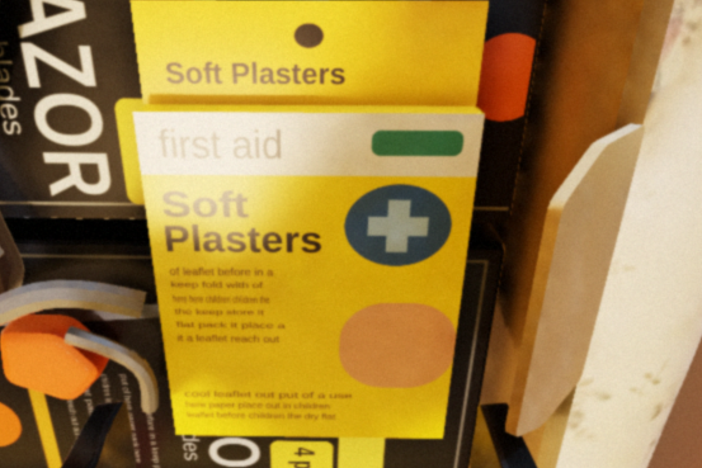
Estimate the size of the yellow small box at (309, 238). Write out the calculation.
Physical size ≈ 11.2 cm
Edges: (309, 0), (309, 436)
Size in the image = 436 - 0 = 436 px
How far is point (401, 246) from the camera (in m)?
0.139
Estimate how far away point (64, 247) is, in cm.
16.9
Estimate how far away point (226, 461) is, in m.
0.204
